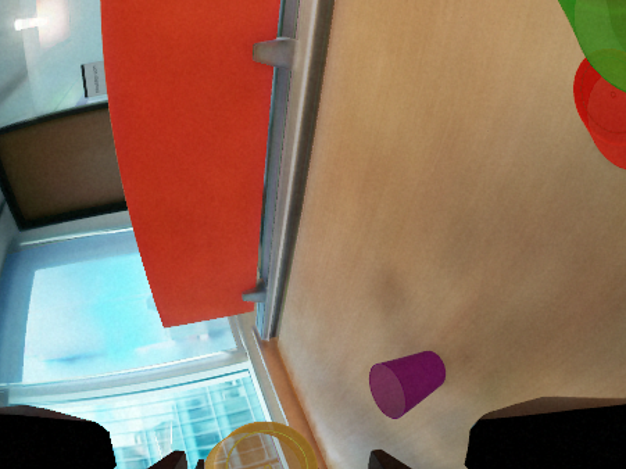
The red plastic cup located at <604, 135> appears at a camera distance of 110 mm.
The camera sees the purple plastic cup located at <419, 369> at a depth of 334 mm.
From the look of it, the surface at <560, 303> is 212 mm from the camera.
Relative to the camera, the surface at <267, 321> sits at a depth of 1012 mm.
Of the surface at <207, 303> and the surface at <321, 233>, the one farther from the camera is the surface at <207, 303>.
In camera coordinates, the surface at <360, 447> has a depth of 579 mm.
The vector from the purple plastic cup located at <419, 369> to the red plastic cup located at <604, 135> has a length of 311 mm.
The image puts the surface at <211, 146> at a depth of 569 mm.
